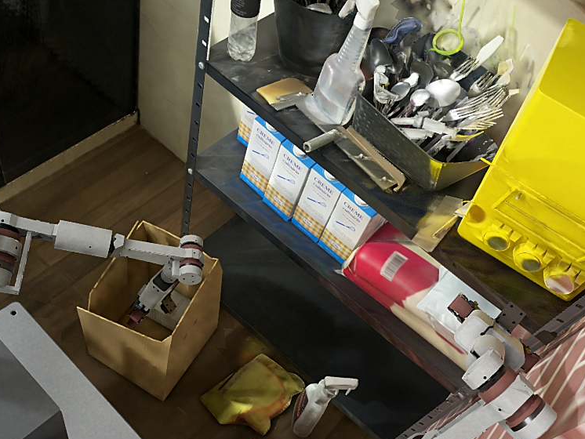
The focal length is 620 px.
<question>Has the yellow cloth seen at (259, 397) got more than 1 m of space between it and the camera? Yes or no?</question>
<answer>Yes.</answer>
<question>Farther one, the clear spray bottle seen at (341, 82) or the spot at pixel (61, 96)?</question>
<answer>spot at pixel (61, 96)</answer>
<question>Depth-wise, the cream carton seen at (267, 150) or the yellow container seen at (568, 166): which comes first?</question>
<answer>yellow container</answer>
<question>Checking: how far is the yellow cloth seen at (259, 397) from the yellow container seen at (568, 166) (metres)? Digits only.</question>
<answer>1.02</answer>
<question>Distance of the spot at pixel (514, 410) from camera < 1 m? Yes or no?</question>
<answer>Yes.</answer>
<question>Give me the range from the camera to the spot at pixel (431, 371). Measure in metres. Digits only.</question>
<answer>1.25</answer>
